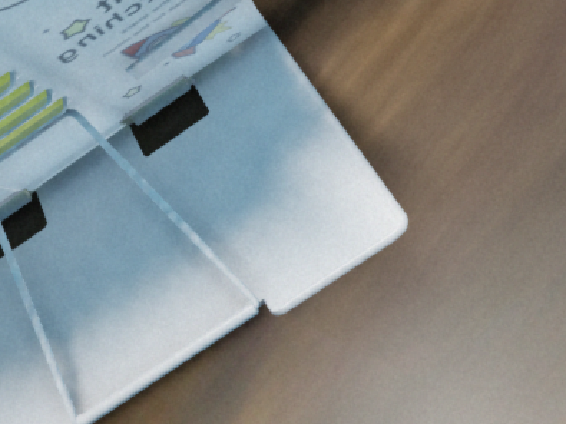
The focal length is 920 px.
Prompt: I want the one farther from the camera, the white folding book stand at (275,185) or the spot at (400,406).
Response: the white folding book stand at (275,185)

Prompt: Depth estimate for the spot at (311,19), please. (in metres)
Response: approx. 0.411 m

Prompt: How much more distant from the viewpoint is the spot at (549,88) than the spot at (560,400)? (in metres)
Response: approx. 0.052 m

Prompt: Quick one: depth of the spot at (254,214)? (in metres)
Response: approx. 0.371 m

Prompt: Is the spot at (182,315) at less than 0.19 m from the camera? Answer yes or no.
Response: no

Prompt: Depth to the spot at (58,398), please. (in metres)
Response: approx. 0.367 m

